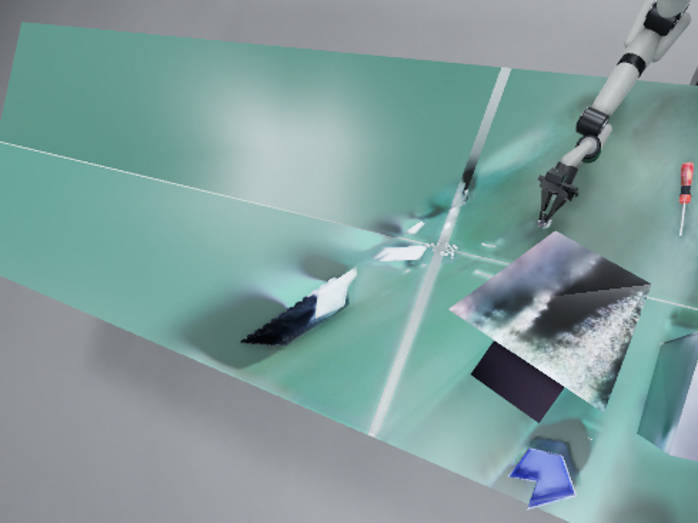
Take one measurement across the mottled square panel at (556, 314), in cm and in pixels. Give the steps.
Physical span: about 25.5 cm
Opposite edges: (525, 361), (597, 254)
Span in the image = sqrt((597 - 525)^2 + (361 - 254)^2) = 129 px
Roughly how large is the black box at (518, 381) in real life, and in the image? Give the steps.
Physical span: about 16.9 cm
Opposite edges: (482, 356), (552, 405)
Span in the image = sqrt((552 - 482)^2 + (405 - 356)^2) = 85 px
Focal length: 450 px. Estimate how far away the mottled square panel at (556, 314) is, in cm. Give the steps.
Distance = focal length * physical span / span in the image = 450 * 25.5 / 129 = 89.0 cm
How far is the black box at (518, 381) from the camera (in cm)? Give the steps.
Distance = focal length * physical span / span in the image = 450 * 16.9 / 85 = 89.5 cm
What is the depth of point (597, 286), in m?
0.892
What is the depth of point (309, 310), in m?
1.471
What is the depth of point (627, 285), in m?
0.876
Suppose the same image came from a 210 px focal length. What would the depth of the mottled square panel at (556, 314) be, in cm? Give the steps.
Distance = focal length * physical span / span in the image = 210 * 25.5 / 129 = 41.5 cm
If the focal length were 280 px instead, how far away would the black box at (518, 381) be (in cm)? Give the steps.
Distance = focal length * physical span / span in the image = 280 * 16.9 / 85 = 55.7 cm
